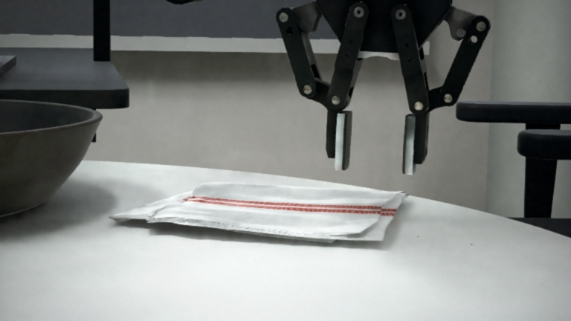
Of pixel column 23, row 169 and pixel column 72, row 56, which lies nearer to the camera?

Pixel column 23, row 169.

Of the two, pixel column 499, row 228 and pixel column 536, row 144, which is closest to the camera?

Pixel column 499, row 228.

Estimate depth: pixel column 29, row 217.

69.1 cm.

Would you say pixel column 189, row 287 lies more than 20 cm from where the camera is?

Yes.

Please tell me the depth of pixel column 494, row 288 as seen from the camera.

53.0 cm.

